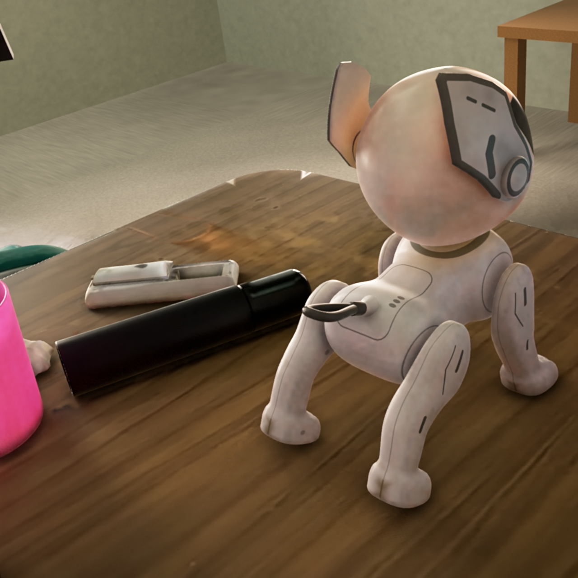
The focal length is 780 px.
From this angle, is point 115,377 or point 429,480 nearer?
point 429,480

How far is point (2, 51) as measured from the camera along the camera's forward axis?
59.2 centimetres

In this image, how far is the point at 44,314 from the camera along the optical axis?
0.639 meters

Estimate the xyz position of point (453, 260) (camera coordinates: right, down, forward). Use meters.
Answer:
(0.091, -0.016, 0.431)

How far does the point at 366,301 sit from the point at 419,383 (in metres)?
0.051

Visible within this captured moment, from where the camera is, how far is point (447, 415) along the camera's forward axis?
0.467 metres

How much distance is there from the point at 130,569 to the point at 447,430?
19.4 centimetres

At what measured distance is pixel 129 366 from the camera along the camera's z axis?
0.526m

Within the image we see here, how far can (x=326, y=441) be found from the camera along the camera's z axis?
460 mm

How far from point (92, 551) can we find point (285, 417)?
0.124 metres

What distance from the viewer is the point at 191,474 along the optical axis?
45.0cm

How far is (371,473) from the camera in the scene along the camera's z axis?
39.6 centimetres

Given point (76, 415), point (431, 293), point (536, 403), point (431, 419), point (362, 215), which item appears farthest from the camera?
point (362, 215)

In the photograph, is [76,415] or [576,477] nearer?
[576,477]

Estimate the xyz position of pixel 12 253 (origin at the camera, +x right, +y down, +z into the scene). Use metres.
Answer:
(-0.266, -0.034, 0.747)

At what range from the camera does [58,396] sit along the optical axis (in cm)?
53.5

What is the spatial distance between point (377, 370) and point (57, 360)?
0.900ft

